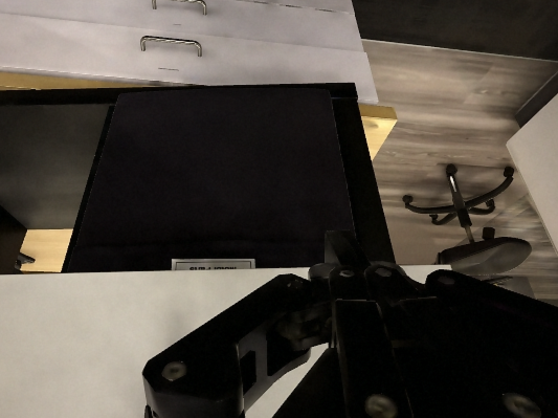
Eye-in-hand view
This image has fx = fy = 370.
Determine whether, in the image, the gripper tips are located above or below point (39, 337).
above
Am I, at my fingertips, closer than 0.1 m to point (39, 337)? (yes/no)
no
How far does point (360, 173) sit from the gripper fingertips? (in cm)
34.5
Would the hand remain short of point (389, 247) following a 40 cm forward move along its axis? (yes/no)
no
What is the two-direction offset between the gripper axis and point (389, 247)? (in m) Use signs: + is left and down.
(-0.118, 0.112)
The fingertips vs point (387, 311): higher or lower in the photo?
higher
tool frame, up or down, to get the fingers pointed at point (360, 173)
down
